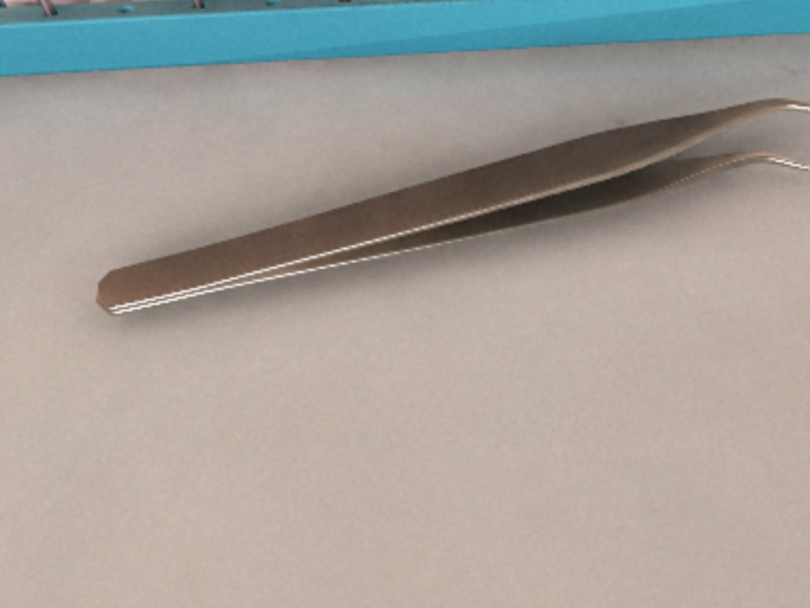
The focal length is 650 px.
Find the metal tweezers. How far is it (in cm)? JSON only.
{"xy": [512, 195], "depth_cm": 9.9}
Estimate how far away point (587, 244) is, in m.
0.10
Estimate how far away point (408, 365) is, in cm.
8.8
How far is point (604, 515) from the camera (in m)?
0.07
